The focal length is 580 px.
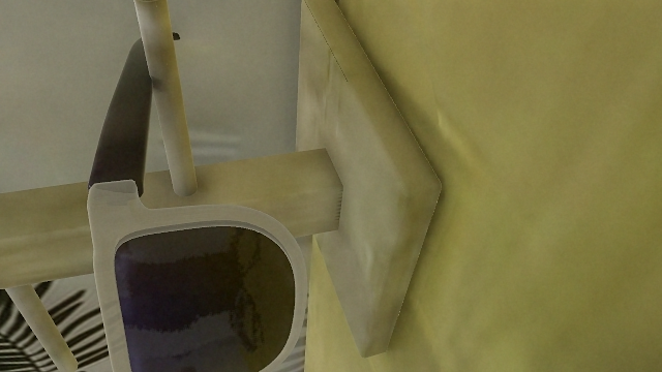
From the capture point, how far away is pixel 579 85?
9.6 cm

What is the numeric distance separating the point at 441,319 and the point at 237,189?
77mm

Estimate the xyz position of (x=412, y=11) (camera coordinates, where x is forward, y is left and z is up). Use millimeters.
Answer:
(149, -21, 44)

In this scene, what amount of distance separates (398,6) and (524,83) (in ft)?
0.187

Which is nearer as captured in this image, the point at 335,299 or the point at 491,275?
the point at 491,275

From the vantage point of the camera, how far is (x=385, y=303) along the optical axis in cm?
19.2

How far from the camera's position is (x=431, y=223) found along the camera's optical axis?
0.163 metres

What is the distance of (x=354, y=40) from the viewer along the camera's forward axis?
0.615 feet

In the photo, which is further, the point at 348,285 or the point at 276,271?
the point at 348,285

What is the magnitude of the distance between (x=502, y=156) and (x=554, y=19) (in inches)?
1.28

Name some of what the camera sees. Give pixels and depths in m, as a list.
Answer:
- wooden display rack (360, 212): 0.186 m

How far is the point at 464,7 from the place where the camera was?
0.410 ft

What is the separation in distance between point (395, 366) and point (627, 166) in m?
0.150

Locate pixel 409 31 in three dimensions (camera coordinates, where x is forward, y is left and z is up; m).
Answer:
(0.153, -0.020, 0.040)

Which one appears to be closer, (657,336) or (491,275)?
(657,336)

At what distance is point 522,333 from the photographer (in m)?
0.129

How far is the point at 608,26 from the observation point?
0.088 metres

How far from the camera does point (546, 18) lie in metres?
0.101
